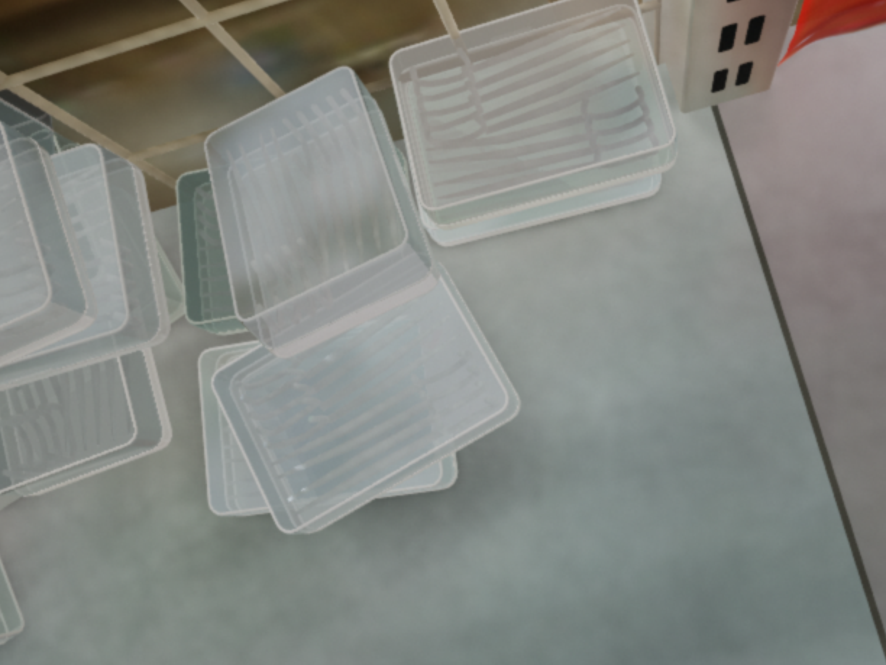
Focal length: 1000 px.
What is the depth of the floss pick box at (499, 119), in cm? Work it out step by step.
Actual size ≈ 7.9 cm
Endpoints: (406, 147), (658, 72)
Apparent size = √((658 - 406)² + (147 - 72)²) = 263 px
Distance from the camera = focal length × actual size / apparent size = 1000 × 7.9 / 263 = 30.0 cm
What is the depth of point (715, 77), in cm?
31.9
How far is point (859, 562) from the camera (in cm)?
30.5
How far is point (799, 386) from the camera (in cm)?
32.0
